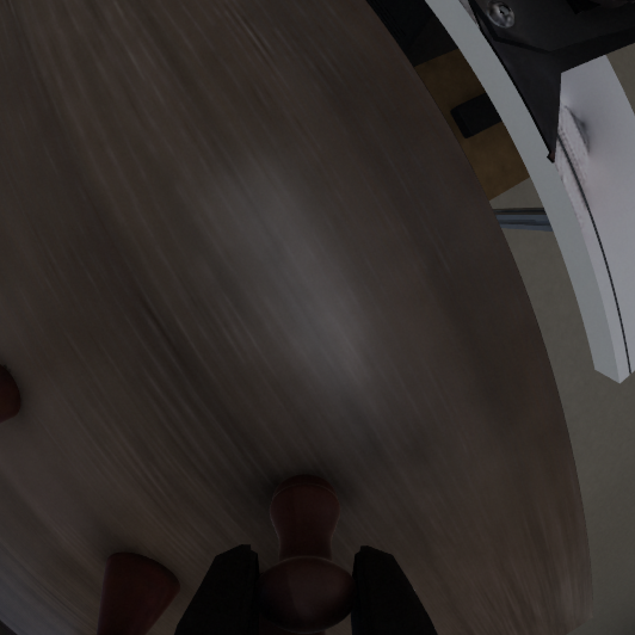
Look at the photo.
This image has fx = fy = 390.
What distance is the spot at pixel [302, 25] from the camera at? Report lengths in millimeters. 97 millimeters.
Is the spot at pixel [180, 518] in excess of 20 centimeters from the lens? Nope.
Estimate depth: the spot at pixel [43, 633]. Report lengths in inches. 6.7 inches.
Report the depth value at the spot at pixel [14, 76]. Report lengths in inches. 3.6 inches.
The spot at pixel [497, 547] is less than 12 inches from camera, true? Yep.
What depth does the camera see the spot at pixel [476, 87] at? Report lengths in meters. 0.595 meters.
